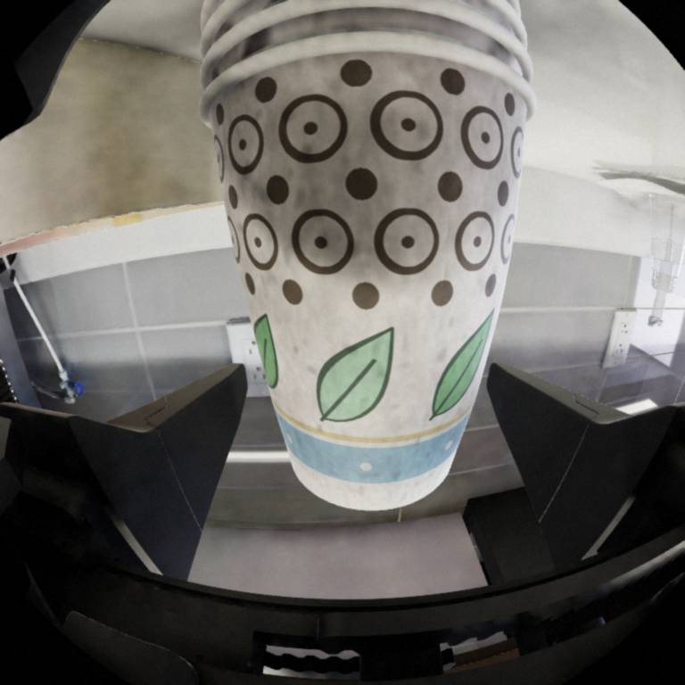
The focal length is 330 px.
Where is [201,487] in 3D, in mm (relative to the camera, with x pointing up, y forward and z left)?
(-39, 78, 38)

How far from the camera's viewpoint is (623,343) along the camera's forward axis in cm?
47.0

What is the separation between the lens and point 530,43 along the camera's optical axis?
71 millimetres

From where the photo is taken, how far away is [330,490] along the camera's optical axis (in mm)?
91

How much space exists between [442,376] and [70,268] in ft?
1.695

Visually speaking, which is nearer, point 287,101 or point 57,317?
point 287,101

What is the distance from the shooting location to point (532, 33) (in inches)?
2.50

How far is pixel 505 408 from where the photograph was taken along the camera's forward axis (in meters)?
0.097

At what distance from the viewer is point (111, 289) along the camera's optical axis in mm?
389

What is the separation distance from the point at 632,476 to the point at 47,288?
0.631 meters

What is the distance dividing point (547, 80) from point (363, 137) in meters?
0.137

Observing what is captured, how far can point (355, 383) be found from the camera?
0.069m

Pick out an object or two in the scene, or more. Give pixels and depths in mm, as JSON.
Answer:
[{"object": "white hose", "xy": [20, 292], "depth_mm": 332}, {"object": "paper cup", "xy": [372, 162], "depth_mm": 47}]

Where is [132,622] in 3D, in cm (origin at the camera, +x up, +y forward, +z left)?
(-4.2, 3.0, 3.2)

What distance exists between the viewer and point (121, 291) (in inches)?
15.41

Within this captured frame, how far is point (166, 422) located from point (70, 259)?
473 mm

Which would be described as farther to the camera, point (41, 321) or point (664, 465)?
point (41, 321)

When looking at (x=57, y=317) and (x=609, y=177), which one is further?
(x=57, y=317)
